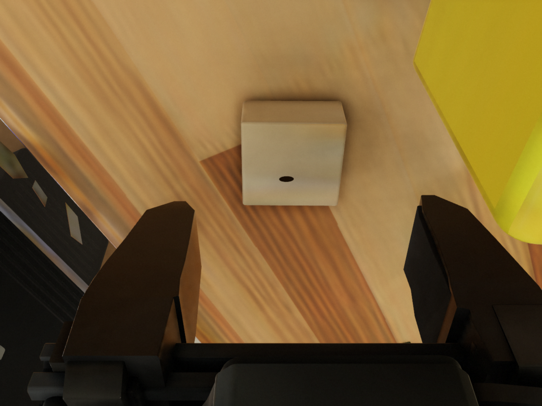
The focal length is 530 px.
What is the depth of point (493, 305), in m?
0.095
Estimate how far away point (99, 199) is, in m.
0.181
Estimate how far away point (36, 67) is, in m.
0.151
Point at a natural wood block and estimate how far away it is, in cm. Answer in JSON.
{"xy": [287, 135], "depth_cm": 15.0}
